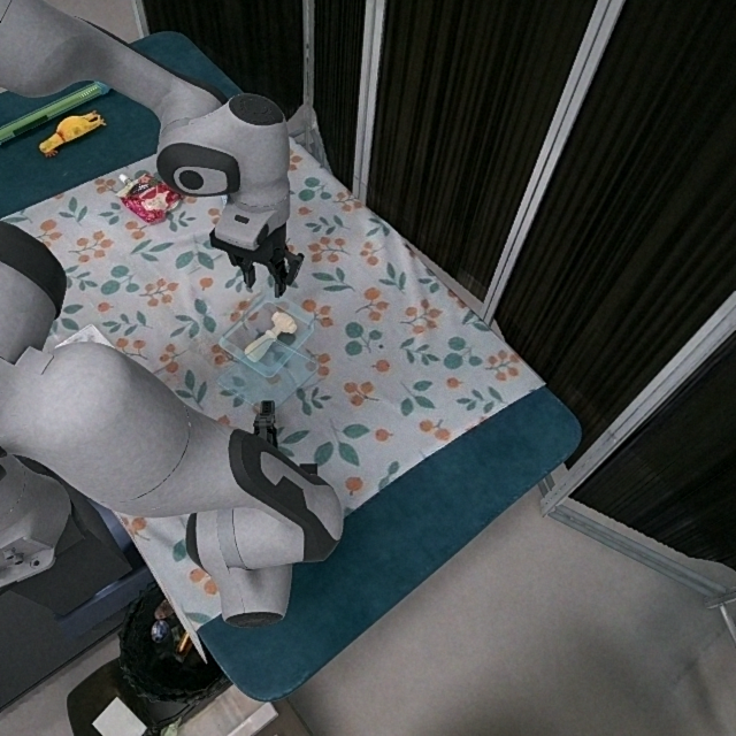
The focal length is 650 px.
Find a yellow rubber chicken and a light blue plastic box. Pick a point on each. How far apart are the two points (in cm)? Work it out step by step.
Yellow rubber chicken: at (76, 124), depth ≈ 139.7 cm
Light blue plastic box: at (266, 298), depth ≈ 123.5 cm
Offset in the image plane ≈ 58.1 cm
Depth offset = 139.7 − 123.5 = 16.2 cm
Distance = √(offset in the image plane² + depth offset²) = √(58.1² + 16.2²) = 60.3 cm
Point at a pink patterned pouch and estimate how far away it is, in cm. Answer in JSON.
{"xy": [148, 188], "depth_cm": 133.7}
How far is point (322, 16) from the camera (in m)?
1.86
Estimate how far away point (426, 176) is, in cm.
170.1
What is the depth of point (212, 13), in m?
1.75
